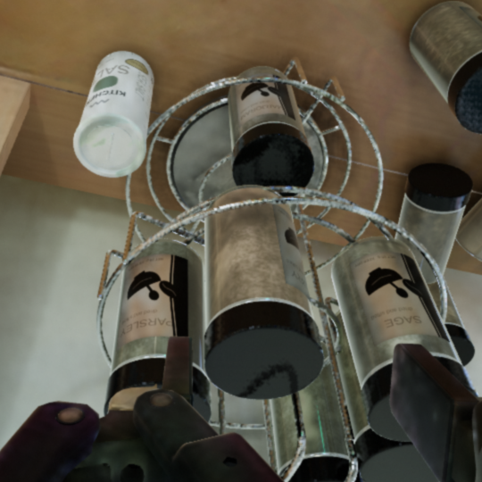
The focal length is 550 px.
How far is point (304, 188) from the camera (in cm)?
26.2
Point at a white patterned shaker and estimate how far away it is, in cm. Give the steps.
Pixel: (126, 94)
Opposite edges: (84, 110), (149, 117)
Apparent size = √((149 − 84)² + (117 − 110)²) = 65 px
Real size ≈ 3.8 cm
Distance = focal length × real size ÷ apparent size = 550 × 3.8 ÷ 65 = 32.2 cm
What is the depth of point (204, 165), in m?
0.408
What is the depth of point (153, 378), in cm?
21.5
